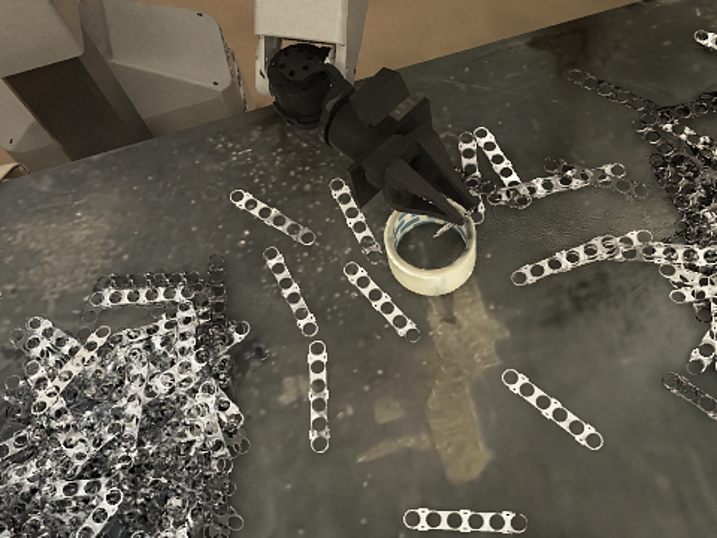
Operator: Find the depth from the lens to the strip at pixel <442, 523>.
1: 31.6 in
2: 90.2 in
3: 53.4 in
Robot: 1
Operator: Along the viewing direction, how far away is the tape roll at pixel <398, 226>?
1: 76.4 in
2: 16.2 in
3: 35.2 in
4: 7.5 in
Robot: 3
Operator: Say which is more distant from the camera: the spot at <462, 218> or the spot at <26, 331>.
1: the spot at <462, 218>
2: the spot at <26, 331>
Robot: 2
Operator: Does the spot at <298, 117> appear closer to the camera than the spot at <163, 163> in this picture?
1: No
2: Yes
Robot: 2
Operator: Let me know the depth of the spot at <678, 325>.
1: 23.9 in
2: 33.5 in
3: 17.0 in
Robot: 2
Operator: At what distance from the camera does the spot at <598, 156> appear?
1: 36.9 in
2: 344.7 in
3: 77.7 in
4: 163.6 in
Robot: 1
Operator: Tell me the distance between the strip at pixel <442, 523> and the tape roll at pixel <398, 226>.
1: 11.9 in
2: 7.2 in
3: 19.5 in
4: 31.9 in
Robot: 1
